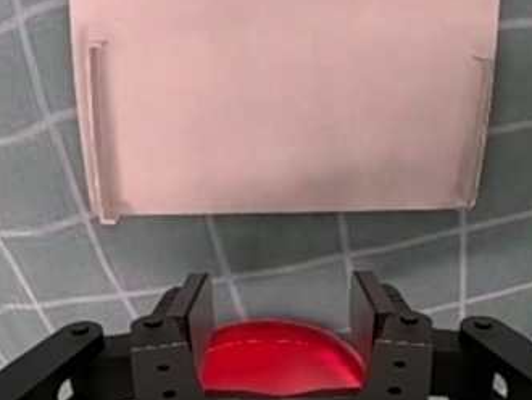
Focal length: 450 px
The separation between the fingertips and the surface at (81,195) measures 8.4 centimetres.
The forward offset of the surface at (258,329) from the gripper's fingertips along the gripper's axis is 2.5 centimetres.
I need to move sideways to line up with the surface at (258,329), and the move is 0.9 centimetres to the left.
